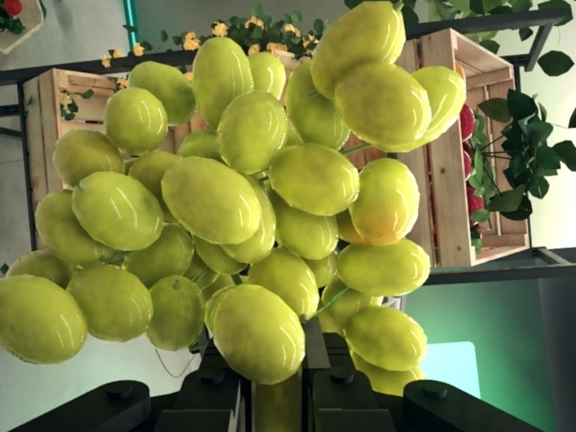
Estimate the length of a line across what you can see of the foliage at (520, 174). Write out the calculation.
Physical span ≈ 25.8 cm
Edge pixels: (518, 220), (525, 93)
Apparent span = √((525 - 518)² + (220 - 93)²) = 127 px
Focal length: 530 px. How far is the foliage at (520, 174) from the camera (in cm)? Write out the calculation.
Distance from the camera = focal length × physical span / apparent span = 530 × 25.8 / 127 = 107.7 cm
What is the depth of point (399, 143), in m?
0.123
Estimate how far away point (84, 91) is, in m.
1.165
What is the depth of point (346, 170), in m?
0.136
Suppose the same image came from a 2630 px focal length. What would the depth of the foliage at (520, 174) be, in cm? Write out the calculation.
Distance from the camera = focal length × physical span / apparent span = 2630 × 25.8 / 127 = 534.3 cm
